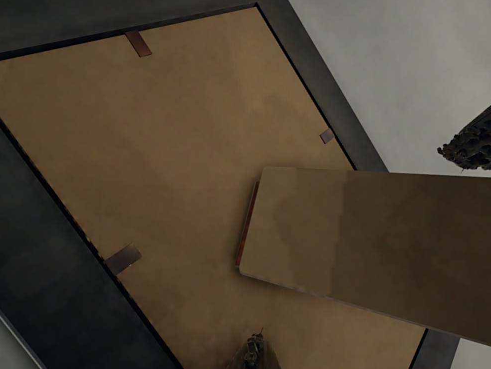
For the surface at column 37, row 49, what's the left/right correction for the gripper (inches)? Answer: left by 2.2
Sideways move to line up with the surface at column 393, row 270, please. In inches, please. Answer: right by 1.5
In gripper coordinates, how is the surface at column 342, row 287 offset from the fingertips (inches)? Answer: right by 0.9, up by 0.5, forward by 0.5
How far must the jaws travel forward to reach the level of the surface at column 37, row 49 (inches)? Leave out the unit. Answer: 0.9
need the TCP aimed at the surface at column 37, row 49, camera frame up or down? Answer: up
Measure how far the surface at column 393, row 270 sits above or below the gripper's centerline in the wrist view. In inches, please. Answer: up by 0.6
